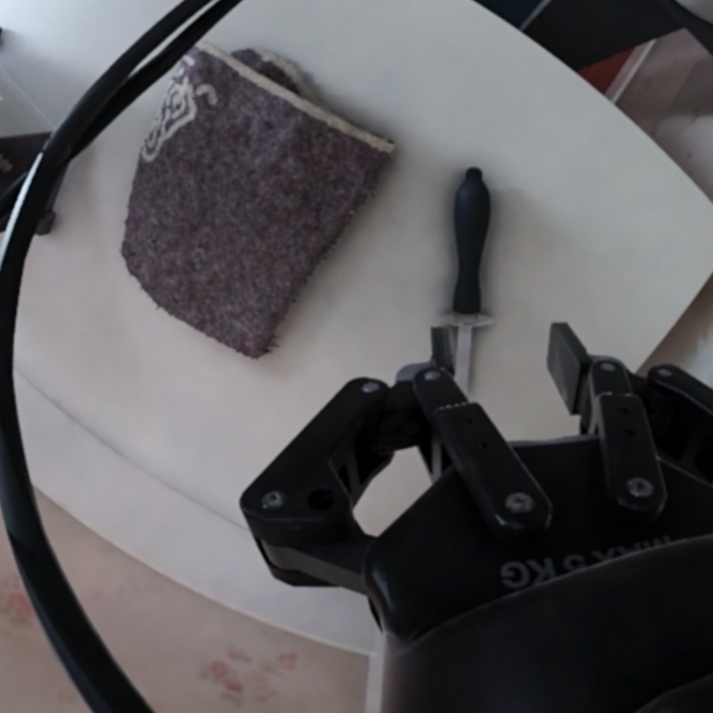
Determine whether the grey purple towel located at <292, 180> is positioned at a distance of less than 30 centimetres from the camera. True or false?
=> True.
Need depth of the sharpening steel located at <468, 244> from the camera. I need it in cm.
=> 25.4 centimetres.
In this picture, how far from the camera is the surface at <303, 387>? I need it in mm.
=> 354 millimetres.
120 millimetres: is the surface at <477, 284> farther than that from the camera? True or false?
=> True.
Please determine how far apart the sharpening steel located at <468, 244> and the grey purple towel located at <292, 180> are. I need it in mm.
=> 119 millimetres.
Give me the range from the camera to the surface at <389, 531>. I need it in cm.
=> 7.8 centimetres.
